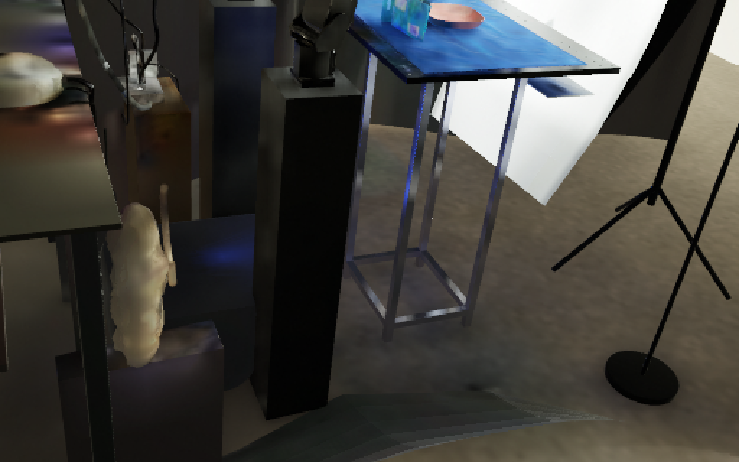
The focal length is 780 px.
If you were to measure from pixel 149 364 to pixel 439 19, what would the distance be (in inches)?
36.83

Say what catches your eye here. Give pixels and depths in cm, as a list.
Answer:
- pink dish [464, 18]: 180.2 cm
- blue packet [416, 23]: 162.1 cm
- lumpy cream container [147, 260]: 119.1 cm

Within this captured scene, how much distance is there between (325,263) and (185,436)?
16.60 inches

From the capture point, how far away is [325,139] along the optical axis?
54.14 inches

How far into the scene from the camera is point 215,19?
1.698 metres

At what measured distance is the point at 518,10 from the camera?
1.929m

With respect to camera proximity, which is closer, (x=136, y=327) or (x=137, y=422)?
(x=136, y=327)

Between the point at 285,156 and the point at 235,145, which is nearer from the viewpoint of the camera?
the point at 285,156

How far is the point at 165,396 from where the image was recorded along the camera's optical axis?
1410mm

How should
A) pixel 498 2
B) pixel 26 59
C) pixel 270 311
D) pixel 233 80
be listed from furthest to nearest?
pixel 498 2 > pixel 233 80 > pixel 270 311 > pixel 26 59

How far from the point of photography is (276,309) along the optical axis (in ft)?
5.047

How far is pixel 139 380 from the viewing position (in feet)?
4.481

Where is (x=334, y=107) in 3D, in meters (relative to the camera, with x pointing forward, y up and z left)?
(1.348, 0.212, 0.061)

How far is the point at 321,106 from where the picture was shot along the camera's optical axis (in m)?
1.336

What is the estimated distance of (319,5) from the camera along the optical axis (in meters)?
1.306

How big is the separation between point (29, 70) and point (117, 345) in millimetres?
460

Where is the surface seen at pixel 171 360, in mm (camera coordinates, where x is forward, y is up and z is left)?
(1372, -226, 348)

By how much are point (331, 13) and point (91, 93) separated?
41.1cm
